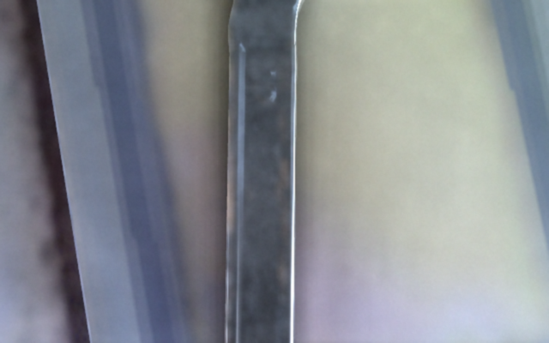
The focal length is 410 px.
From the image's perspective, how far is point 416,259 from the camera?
0.330 feet

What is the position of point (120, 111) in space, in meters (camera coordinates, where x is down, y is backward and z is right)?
(-0.015, -0.101, -0.038)

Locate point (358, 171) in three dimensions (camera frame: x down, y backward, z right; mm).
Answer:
(0, -101, 21)

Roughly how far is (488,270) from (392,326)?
28 mm

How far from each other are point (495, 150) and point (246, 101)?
0.06 metres

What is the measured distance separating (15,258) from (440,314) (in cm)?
11.0

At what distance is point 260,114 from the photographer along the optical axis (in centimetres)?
9.5

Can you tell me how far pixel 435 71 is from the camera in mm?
103

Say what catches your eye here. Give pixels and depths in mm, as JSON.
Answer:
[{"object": "silver wrench", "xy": [259, 213], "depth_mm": 94}]

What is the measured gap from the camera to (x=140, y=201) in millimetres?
100

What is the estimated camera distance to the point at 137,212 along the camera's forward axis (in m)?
0.10

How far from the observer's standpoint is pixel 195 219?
100 mm

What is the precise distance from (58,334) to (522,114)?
13.2 centimetres

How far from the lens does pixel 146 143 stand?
0.10 meters

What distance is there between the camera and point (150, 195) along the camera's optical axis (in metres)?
0.10
